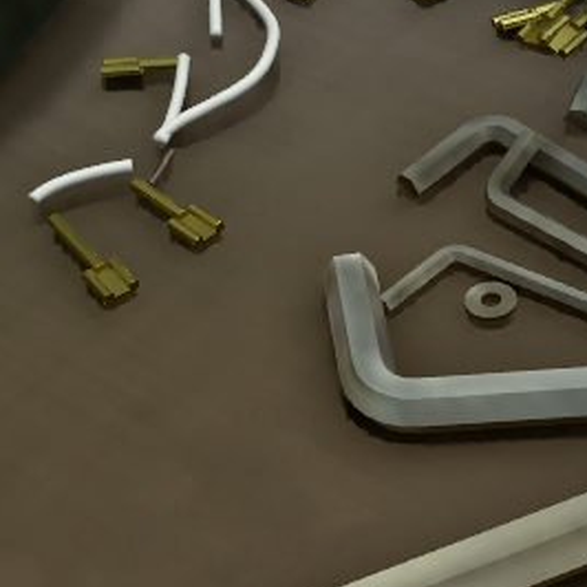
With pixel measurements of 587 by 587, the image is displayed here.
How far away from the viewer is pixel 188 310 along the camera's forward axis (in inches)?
16.96

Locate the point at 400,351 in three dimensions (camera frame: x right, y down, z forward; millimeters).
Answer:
(18, 10, 419)

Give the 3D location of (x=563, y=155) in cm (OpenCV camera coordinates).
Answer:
(4.8, -2.5, 44.2)

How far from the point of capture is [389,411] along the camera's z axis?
1.312ft

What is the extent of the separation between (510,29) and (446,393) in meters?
0.107

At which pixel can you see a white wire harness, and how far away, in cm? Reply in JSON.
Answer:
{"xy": [572, 34], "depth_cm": 47.4}

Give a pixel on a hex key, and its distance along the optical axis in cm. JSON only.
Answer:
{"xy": [374, 369], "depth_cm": 40.4}

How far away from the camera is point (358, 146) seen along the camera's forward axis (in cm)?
45.8

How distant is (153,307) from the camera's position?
43.2cm

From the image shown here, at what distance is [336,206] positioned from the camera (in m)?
0.447

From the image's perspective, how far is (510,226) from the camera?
439 millimetres

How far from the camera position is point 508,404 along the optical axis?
39.8 cm

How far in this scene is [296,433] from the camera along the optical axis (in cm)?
40.7
